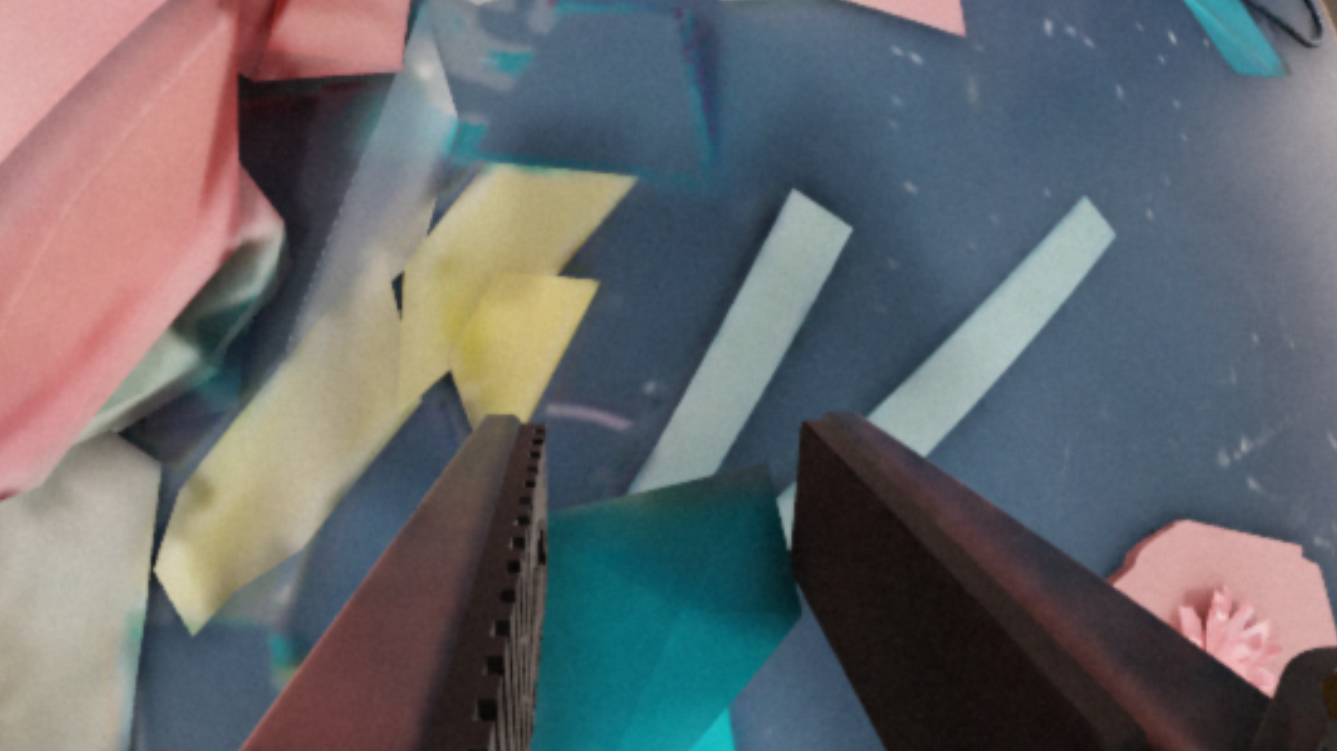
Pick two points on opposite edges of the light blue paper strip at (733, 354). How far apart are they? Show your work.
Physical span ≈ 1.6 cm
Edge pixels: (711, 342), (771, 374)
Span in the image = sqrt((771 - 711)^2 + (374 - 342)^2) = 68 px
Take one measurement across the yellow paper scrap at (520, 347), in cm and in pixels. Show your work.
Physical span ≈ 2.3 cm
Edge pixels: (467, 319), (557, 366)
Span in the image = sqrt((557 - 467)^2 + (366 - 319)^2) = 102 px
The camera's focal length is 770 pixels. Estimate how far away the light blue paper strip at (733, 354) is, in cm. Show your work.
Depth = focal length * physical span / span in the image = 770 * 1.6 / 68 = 18.1 cm
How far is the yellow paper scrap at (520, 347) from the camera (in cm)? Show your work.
Depth = focal length * physical span / span in the image = 770 * 2.3 / 102 = 17.4 cm
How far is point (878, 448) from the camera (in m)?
0.075
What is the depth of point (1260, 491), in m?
0.175
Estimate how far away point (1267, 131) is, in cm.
22.3
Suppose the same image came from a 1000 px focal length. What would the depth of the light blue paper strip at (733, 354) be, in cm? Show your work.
Depth = focal length * physical span / span in the image = 1000 * 1.6 / 68 = 23.5 cm
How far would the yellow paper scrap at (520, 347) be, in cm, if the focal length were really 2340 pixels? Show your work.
Depth = focal length * physical span / span in the image = 2340 * 2.3 / 102 = 52.8 cm
